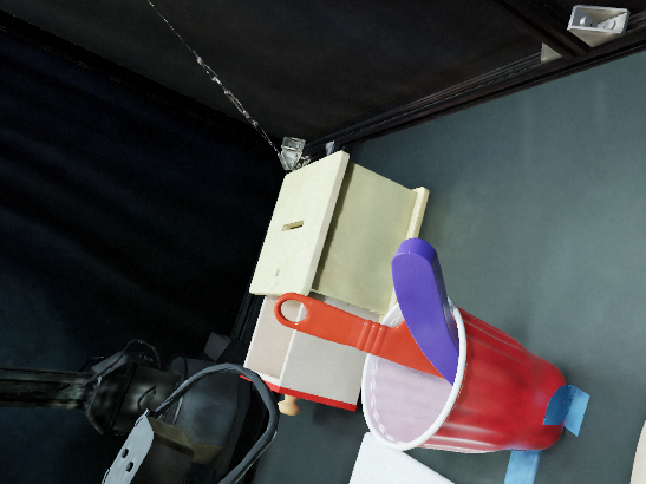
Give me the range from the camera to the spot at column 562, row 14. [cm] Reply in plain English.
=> Maybe 43.2 cm.
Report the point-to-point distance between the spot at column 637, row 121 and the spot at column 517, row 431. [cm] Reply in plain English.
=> Estimated: 23.3 cm.
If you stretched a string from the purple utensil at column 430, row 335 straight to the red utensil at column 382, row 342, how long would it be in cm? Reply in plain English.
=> Somewhere around 5.5 cm.
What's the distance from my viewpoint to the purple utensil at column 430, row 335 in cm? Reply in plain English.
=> Roughly 33.9 cm.
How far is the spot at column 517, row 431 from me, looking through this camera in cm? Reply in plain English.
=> Maybe 34.1 cm.
